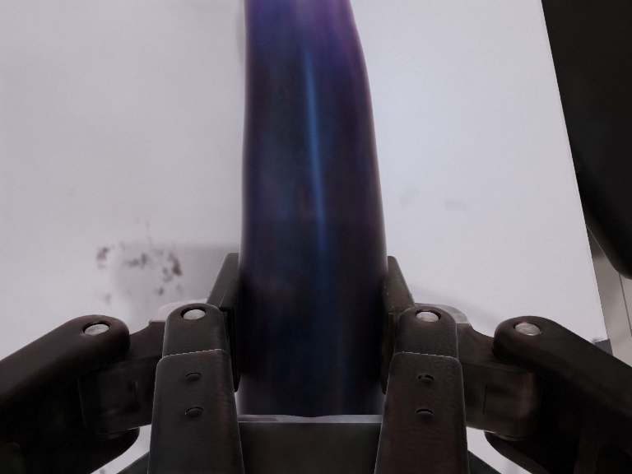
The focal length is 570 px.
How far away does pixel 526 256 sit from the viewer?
0.230 metres

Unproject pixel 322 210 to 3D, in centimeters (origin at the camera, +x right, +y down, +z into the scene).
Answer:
(0.1, -0.6, 13.1)

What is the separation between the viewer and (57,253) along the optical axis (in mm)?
230

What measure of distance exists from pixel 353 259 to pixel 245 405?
0.147 ft

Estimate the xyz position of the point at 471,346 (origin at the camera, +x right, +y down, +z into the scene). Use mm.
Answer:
(32, 23, 117)

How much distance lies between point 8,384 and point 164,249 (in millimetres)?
138

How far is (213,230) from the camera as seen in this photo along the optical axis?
229 millimetres

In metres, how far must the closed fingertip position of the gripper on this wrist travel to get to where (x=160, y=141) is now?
0.102

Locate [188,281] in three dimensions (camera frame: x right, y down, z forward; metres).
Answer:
(-0.052, 0.018, 0.231)

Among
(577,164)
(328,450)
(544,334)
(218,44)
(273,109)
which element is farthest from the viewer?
(577,164)

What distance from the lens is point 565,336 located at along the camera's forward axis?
0.358ft

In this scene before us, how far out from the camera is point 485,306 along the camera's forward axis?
232mm

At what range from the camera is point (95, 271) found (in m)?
0.231

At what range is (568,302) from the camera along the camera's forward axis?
231mm

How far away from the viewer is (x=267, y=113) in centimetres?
13.3

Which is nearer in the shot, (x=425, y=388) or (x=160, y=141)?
(x=425, y=388)

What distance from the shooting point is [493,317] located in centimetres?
23.2

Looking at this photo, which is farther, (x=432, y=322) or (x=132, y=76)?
(x=132, y=76)

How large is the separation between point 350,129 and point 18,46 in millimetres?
163

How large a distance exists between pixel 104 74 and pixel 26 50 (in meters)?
0.032

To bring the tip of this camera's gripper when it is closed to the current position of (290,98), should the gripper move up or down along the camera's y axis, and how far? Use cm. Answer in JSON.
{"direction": "up", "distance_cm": 4.7}

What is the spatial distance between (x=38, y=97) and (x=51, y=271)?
0.070 m

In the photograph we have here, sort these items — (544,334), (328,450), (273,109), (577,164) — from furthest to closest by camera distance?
(577,164), (273,109), (544,334), (328,450)

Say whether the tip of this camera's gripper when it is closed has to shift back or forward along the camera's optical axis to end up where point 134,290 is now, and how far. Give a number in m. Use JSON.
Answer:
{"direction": "forward", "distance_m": 0.066}

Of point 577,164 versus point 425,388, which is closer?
point 425,388

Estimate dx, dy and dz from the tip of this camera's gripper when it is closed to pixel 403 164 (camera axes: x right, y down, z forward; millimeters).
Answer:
(36, -44, 62)

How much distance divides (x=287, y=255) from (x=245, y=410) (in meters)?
0.040
